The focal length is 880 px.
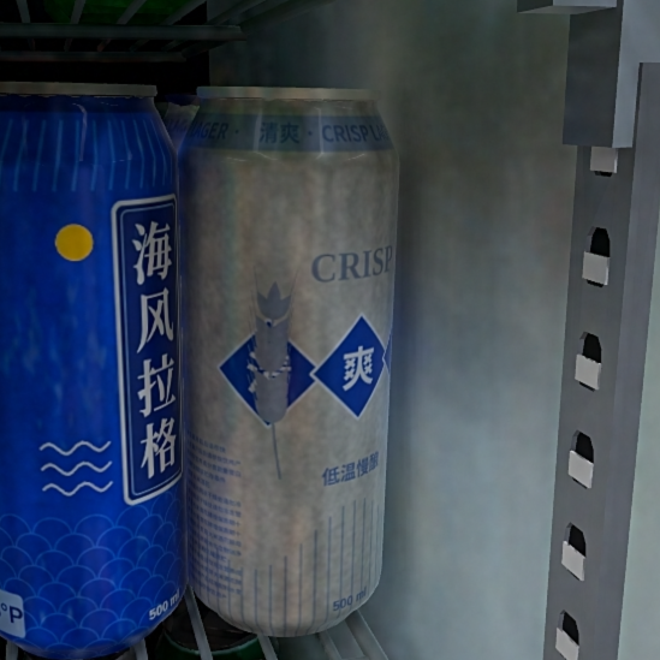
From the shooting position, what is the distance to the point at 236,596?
26.6 centimetres

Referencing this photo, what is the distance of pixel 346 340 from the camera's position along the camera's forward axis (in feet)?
0.81

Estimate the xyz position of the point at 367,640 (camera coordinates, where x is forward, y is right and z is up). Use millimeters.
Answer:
(280, 12, -100)

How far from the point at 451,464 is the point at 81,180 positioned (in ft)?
0.42

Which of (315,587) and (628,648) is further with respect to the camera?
(315,587)

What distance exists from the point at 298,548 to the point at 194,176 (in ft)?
0.37

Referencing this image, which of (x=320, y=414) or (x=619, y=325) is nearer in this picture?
(x=619, y=325)

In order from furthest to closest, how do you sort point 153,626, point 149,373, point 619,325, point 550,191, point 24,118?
point 153,626, point 149,373, point 24,118, point 550,191, point 619,325

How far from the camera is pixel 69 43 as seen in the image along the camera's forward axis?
0.47 m

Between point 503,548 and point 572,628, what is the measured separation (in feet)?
0.13

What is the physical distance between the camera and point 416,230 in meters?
0.27

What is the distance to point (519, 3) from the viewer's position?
0.16m

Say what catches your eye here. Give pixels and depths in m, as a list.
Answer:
- blue can [87,272]: 0.226 m
- silver can [326,190]: 0.234 m

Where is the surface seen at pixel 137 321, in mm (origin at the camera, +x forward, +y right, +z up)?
(238, -52, 2)

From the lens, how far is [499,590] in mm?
230

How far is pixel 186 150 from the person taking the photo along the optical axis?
0.25 m

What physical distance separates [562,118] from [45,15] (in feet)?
1.45

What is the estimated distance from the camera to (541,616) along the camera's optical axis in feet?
0.69
